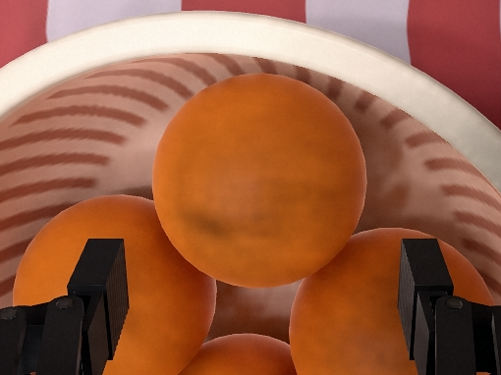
Which direction along each gripper axis, and how far, to get the fingertips on the orange @ (242, 212) in centimeters? Digits only. Count right and down and forward as positive. (-0.6, -0.3, 2.6)
How much space is there between your fingertips and pixel (369, 50) in centimeters? Digits only. 5.6
From the fingertips, how far forward (along the gripper axis) is pixel (281, 353) in centimeters? Digits only. 5.1
Are the gripper and pixel (386, 90) aligned to within 2 centimeters? Yes or no? No
Does the hand's line of travel pass pixel (281, 353) at a distance of 3 centimeters or less? Yes or no? No
